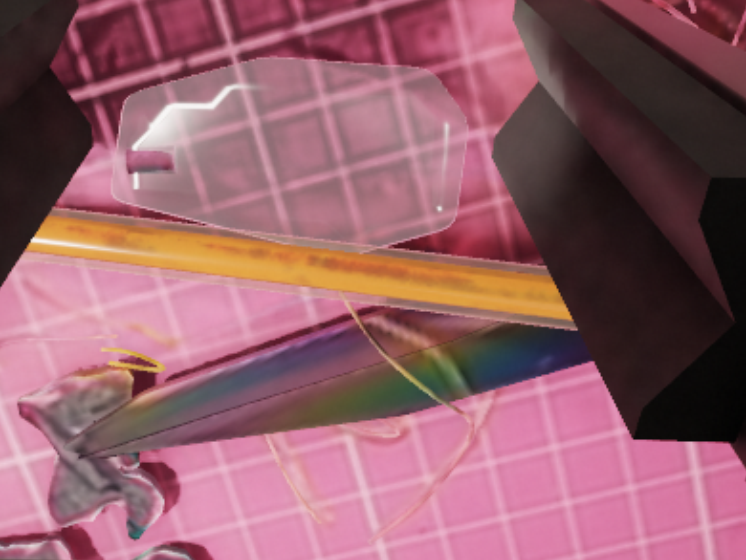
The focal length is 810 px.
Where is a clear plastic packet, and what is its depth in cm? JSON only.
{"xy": [305, 157], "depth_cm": 10.6}
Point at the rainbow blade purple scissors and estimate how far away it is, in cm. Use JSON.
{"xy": [261, 390], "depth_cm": 11.5}
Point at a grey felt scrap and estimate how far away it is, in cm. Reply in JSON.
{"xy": [138, 494], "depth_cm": 12.4}
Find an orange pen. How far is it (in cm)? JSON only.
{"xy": [349, 272], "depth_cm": 10.4}
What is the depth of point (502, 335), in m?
0.11
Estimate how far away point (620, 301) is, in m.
0.07
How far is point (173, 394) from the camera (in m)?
0.12
